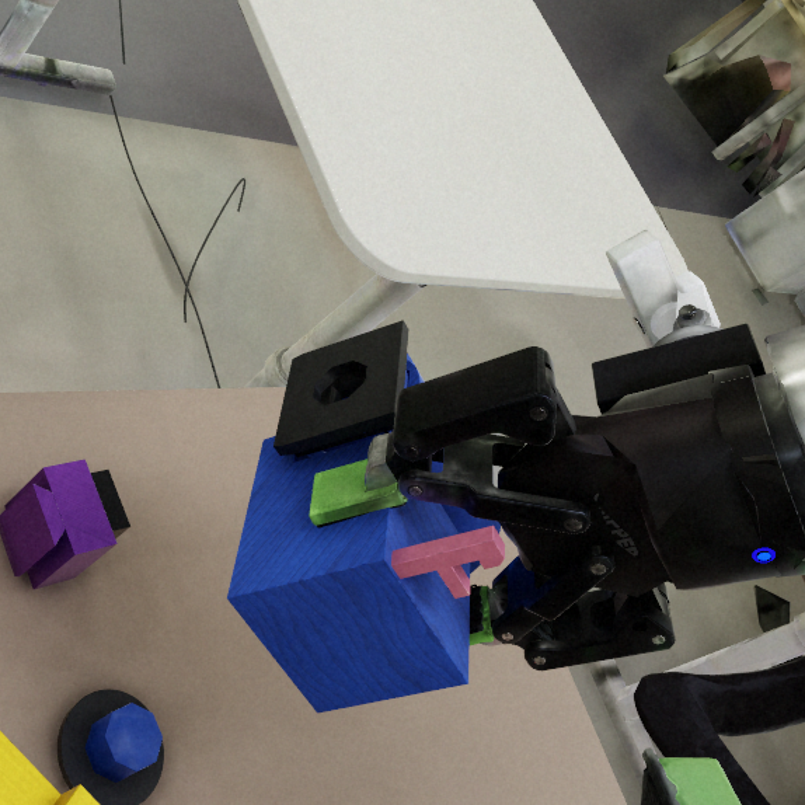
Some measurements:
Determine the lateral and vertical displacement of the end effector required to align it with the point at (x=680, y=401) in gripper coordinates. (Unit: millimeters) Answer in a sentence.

Move 130 millimetres right and 41 millimetres down.

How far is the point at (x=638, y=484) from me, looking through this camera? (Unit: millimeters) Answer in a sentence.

It's roughly 384 millimetres from the lens.

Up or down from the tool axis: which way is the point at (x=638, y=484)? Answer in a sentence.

Move down.

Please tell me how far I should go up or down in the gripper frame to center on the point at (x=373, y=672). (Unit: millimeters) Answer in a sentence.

Move the gripper 159 millimetres down.

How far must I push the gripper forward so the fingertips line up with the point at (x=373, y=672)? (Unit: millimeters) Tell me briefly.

About 256 millimetres along the axis.

